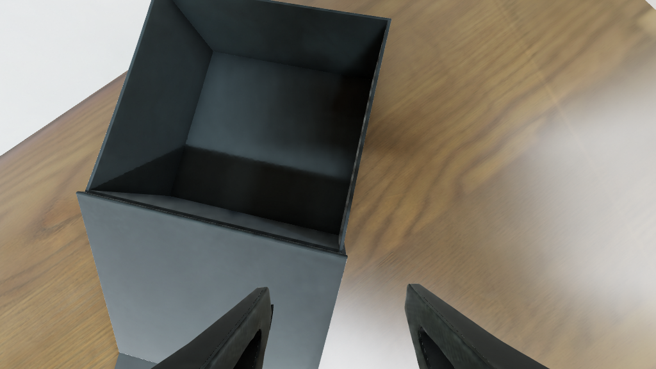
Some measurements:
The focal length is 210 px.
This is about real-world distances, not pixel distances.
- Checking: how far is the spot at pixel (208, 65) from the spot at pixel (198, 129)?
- Approximately 7.8 centimeters.
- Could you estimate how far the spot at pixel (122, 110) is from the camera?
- Approximately 16.6 centimeters.
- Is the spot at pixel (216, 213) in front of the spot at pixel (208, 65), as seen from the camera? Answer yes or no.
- Yes.
